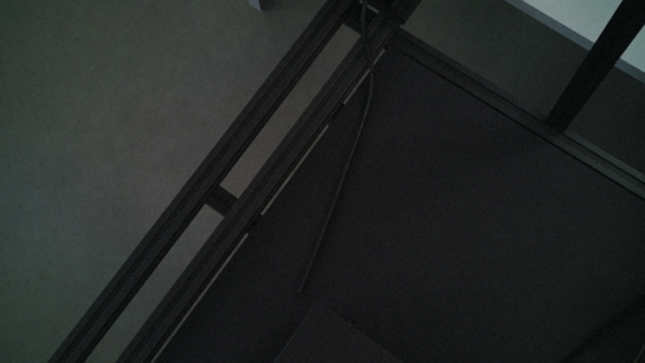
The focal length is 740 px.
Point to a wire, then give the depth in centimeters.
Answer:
(304, 279), 97.4 centimeters

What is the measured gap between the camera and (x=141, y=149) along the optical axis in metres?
1.791

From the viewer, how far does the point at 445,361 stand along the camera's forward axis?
0.942 metres

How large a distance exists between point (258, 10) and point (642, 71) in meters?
1.090

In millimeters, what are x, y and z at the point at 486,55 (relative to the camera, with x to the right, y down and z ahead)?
(402, -310, 1817)

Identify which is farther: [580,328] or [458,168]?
[458,168]

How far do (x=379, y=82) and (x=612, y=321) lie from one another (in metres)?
0.442

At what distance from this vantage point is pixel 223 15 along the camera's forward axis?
1875 millimetres

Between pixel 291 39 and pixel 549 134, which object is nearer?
pixel 549 134

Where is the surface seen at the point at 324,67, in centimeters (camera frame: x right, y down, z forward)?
(0.5, -28.0, 182.6)

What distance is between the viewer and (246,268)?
3.250 ft

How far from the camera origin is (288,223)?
1.004 meters

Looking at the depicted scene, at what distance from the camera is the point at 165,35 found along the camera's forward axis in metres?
1.867

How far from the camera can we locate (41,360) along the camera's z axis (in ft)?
5.479

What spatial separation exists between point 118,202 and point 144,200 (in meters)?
0.062

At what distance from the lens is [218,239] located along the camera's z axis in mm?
984

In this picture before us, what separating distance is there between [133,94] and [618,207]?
1232 millimetres

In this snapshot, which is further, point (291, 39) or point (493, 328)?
point (291, 39)
